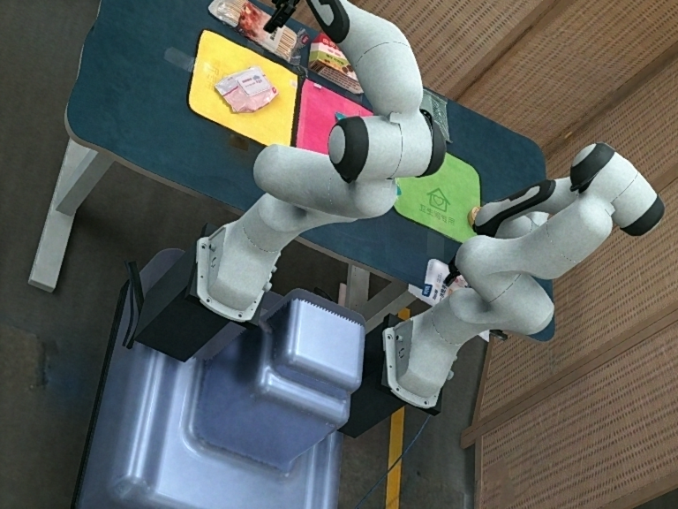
Operator: How far away does the yellow mat at [205, 75] sit from the point where this was shot?
A. 11.24 m B. 22.11 m C. 2.90 m D. 5.71 m
Robot: C
Operator: How far away does pixel [664, 391] sit from the point where this was shot?
A. 5.60 m B. 3.10 m
Robot: B
Operator: How far away does pixel [365, 350] sit from the point where this was shot?
A. 2.89 m B. 1.68 m
Robot: A
Operator: How far away does pixel [547, 202] sit from the point where this was shot?
A. 1.51 m B. 2.63 m
Robot: B
Operator: How far away does pixel [622, 84] sit from the point where this was shot?
A. 3.93 m B. 8.53 m
Robot: A
Operator: How far away does pixel [387, 383] sit from the point where this was shot?
A. 2.72 m B. 5.84 m
Robot: A
Operator: what depth is pixel [520, 431] at
A. 0.84 m B. 3.57 m C. 1.73 m
Robot: B
Operator: What's the distance from my viewpoint to pixel [644, 497]?
A. 3.00 m B. 1.77 m C. 1.05 m D. 5.08 m
Robot: A
